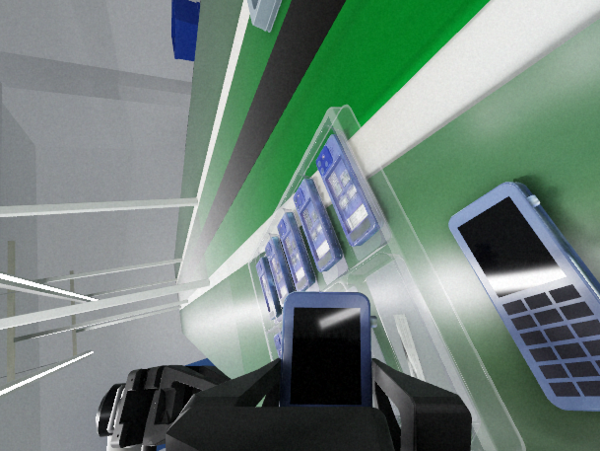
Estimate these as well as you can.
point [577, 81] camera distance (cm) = 13
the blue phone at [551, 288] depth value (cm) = 14
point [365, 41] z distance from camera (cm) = 27
